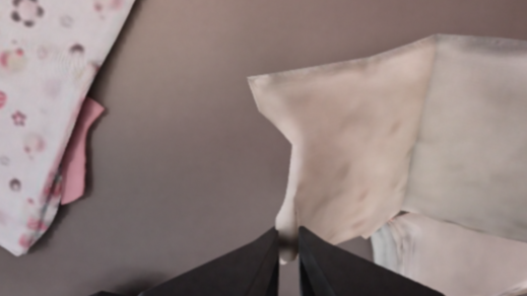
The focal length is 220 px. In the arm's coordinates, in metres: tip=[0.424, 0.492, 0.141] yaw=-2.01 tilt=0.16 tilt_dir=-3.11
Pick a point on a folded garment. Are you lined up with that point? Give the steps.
Folded garment: pixel (399, 244)
Where the gripper would land: (279, 150)
Offset right in the image ≈ 0.139 m
Offset up in the image ≈ -0.115 m
Image right, in the arm's axes = (cos(yaw), sin(yaw)) = (cos(-2.01), sin(-2.01)) = (-0.425, -0.905)
Image up, in the arm's axes = (-sin(yaw), cos(yaw)) = (0.905, -0.425)
Move = offset right × image right + offset up × image up = 0.139 × (-0.425, -0.905) + (-0.115) × (0.905, -0.425) = (-0.163, -0.077) m
Target = tip + move = (0.424, 0.492) + (-0.163, -0.077) = (0.261, 0.415) m
Length of the move = √((-0.163)² + (-0.077)²) = 0.180 m
Lined up (within 0.02 m)? 0.180 ≥ 0.02, so no
